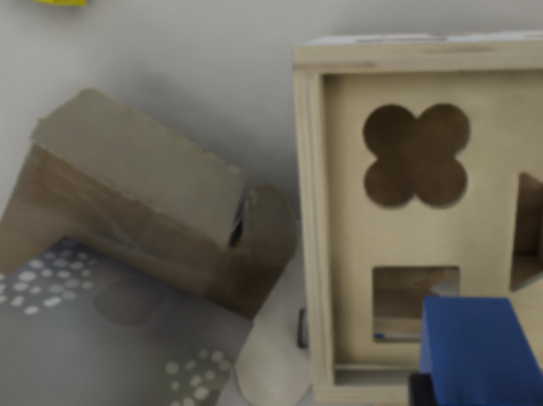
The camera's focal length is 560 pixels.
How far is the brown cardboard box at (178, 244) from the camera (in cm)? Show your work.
Physical span ≈ 14.6 cm
Edge pixels: (14, 186), (277, 280)
Apparent span = √((277 − 14)² + (280 − 186)²) = 279 px
Depth = focal length × physical span / apparent span = 560 × 14.6 / 279 = 29.3 cm
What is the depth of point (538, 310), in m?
0.23
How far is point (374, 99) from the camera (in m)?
0.20
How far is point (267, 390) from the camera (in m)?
0.40
